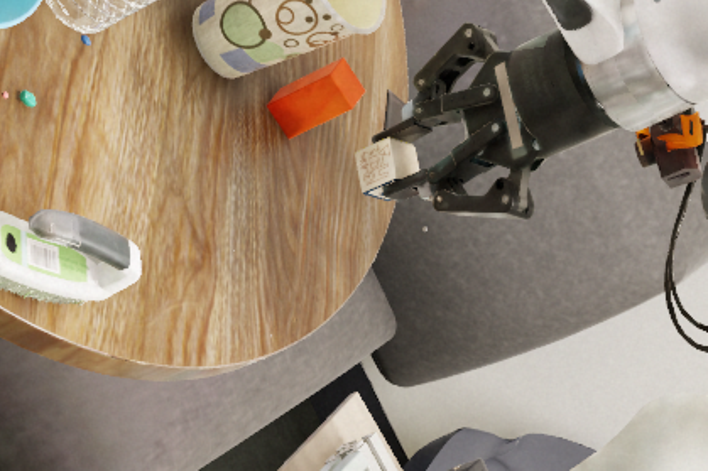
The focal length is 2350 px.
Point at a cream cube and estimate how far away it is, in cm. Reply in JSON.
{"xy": [397, 162], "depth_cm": 157.1}
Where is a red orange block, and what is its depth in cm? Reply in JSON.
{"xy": [320, 95], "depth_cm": 163.4}
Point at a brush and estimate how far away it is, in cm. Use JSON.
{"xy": [88, 265], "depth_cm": 139.2}
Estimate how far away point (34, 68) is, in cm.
146.7
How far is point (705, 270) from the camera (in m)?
3.004
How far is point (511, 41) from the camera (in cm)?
278.2
